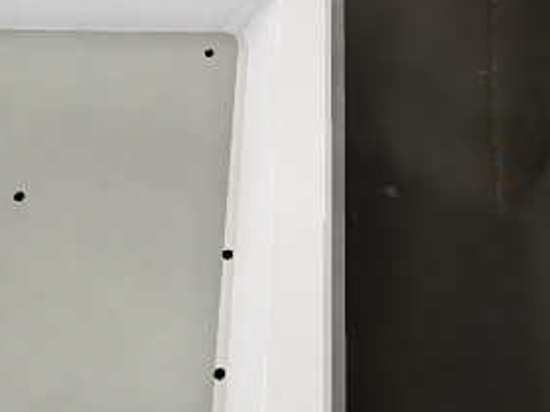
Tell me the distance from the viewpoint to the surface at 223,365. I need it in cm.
15.0
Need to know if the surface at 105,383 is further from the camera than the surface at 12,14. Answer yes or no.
no
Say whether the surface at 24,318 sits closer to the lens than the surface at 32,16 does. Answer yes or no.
yes
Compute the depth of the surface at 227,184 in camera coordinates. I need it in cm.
16.7
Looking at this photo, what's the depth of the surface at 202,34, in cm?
18.5
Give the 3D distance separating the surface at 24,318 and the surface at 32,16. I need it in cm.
8.2
